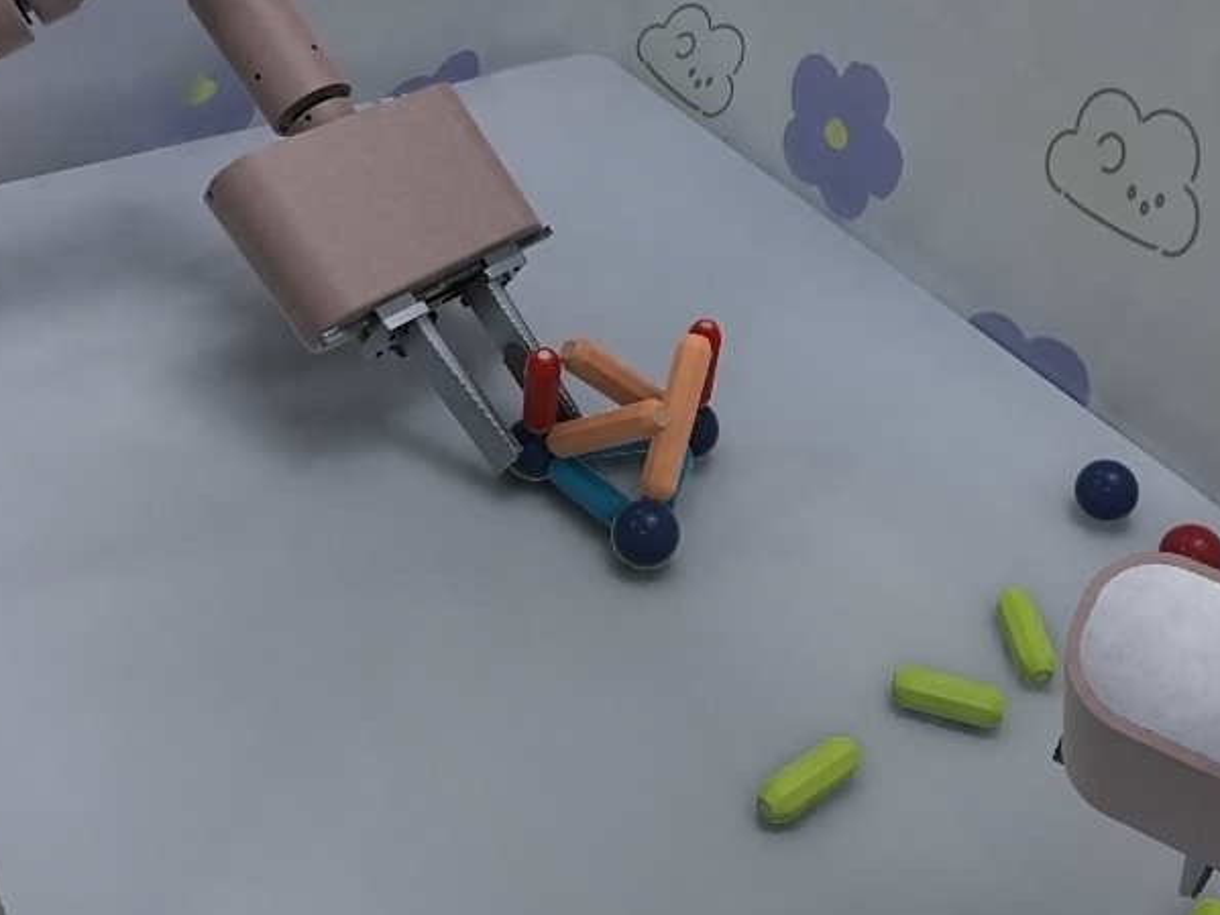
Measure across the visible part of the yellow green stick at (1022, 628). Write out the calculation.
True span ~ 4.9 cm
Opposite edges: (1007, 589), (1044, 683)
Apparent span = sqrt((1044 - 1007)**2 + (683 - 589)**2) = 101 px
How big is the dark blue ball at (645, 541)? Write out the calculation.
True span ~ 3.3 cm
Opposite edges: (645, 499), (645, 568)
Apparent span = 568 - 499 = 69 px
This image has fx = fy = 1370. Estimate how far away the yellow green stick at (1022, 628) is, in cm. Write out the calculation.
Depth = focal length * true span / apparent span = 1370 * 4.9 / 101 = 66.5 cm
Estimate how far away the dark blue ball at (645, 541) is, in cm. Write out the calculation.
Depth = focal length * true span / apparent span = 1370 * 3.3 / 69 = 65.5 cm
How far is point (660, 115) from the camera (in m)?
1.06
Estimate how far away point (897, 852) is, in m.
0.57
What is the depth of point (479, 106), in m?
1.03
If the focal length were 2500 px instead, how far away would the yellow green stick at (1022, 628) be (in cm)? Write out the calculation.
Depth = focal length * true span / apparent span = 2500 * 4.9 / 101 = 121.3 cm
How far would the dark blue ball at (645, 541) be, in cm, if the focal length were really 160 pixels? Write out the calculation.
Depth = focal length * true span / apparent span = 160 * 3.3 / 69 = 7.7 cm
